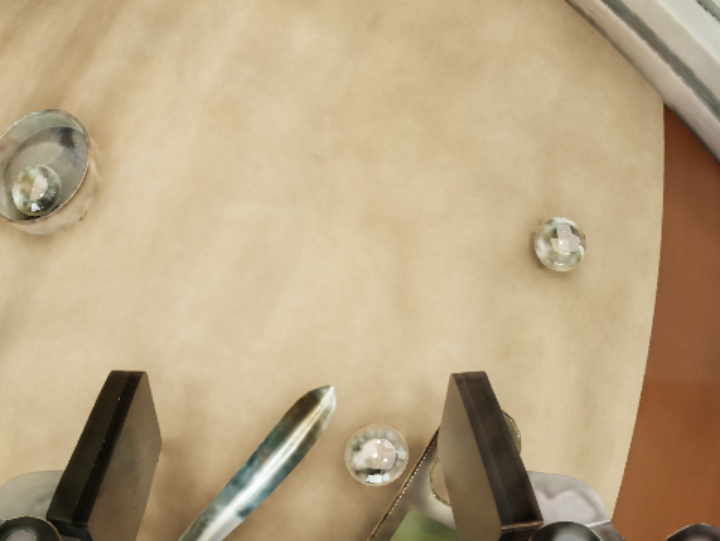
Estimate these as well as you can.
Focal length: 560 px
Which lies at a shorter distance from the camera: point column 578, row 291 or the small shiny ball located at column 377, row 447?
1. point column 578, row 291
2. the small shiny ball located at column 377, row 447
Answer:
2
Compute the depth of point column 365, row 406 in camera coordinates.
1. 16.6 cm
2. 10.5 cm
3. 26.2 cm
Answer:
1
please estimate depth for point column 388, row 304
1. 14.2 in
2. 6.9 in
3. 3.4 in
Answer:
2
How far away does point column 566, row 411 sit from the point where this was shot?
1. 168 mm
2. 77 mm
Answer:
1
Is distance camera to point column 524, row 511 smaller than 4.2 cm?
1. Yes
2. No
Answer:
2
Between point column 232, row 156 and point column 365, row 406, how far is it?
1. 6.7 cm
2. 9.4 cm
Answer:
2
